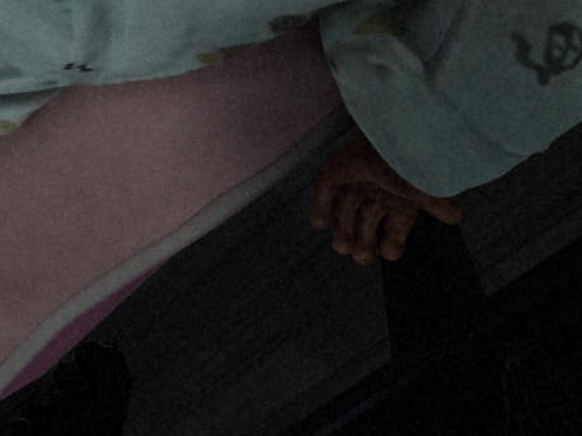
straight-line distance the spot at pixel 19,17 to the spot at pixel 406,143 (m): 0.094
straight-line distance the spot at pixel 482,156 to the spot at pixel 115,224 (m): 0.129
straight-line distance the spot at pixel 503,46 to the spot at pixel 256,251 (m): 1.046
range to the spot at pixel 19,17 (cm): 11.4
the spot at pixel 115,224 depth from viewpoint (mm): 188
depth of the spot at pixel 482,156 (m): 0.120
